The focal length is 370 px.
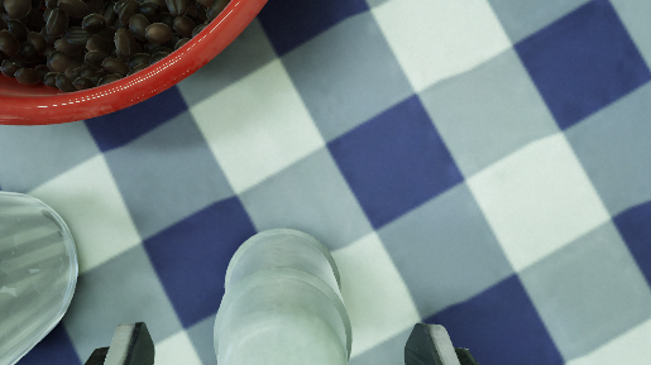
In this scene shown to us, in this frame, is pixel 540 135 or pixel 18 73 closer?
pixel 18 73

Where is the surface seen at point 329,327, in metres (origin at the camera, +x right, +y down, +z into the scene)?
(0.000, 0.033, 0.086)

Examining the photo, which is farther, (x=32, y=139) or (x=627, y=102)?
(x=627, y=102)

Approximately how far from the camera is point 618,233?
0.554ft

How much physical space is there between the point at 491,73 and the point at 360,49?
54mm

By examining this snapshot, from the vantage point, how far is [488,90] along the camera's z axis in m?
0.162

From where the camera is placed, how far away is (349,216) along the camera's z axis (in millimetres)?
156

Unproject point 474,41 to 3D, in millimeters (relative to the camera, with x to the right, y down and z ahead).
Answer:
(60, -59, 161)

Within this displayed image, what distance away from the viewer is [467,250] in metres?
0.162

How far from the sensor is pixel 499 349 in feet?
0.538

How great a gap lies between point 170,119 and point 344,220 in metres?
0.084

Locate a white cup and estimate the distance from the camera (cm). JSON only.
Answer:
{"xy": [283, 332], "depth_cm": 8.2}

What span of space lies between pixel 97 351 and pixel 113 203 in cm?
6.9

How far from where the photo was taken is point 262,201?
151 millimetres

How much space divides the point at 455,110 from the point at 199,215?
0.376ft

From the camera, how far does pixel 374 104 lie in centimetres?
15.6

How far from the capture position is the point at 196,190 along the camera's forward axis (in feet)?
0.485

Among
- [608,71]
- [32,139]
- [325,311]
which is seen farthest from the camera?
[608,71]
